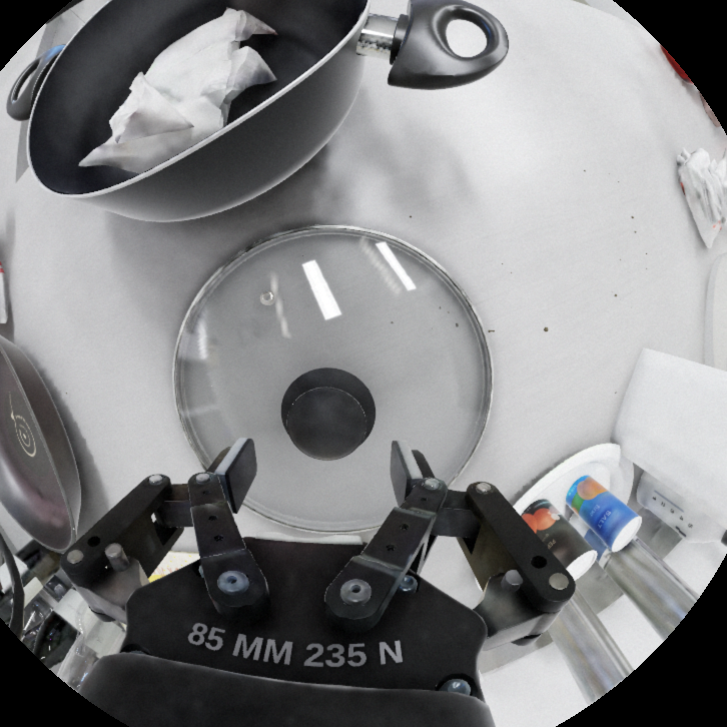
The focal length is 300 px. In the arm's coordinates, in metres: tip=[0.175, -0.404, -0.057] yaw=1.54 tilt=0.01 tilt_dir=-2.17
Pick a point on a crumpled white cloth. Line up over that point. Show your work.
Crumpled white cloth: pixel (217, 68)
Where the gripper would land: (324, 441)
Error right in the image: about -0.079 m
Error up in the image: about 0.250 m
Image right, in the arm's axes = (cos(yaw), sin(yaw)) = (cos(1.54), sin(1.54)) = (0.031, 1.000)
Image up, in the arm's axes = (-sin(yaw), cos(yaw)) = (-1.000, 0.031)
Move = error right * image right + error up * image up = -0.079 * (0.031, 1.000) + 0.250 * (-1.000, 0.031) = (-0.252, -0.071) m
New position = tip + move = (0.175, -0.404) + (-0.252, -0.071) = (-0.077, -0.475) m
Distance to move = sqrt((-0.252)^2 + (-0.071)^2) = 0.262 m
Lined up before moving (within 0.02 m)? 0.262 >= 0.02, so no
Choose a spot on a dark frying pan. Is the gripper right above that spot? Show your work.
Dark frying pan: pixel (34, 468)
Where the gripper would land: (324, 441)
Error right in the image: about -0.419 m
Error up in the image: about -0.127 m
Image right, in the arm's axes = (cos(yaw), sin(yaw)) = (cos(1.54), sin(1.54)) = (0.031, 1.000)
Image up, in the arm's axes = (-sin(yaw), cos(yaw)) = (-1.000, 0.031)
Move = error right * image right + error up * image up = -0.419 * (0.031, 1.000) + (-0.127) * (-1.000, 0.031) = (0.114, -0.423) m
New position = tip + move = (0.175, -0.404) + (0.114, -0.423) = (0.289, -0.827) m
Distance to move = sqrt(0.114^2 + (-0.423)^2) = 0.438 m
Lined up (within 0.02 m)? 0.438 >= 0.02, so no
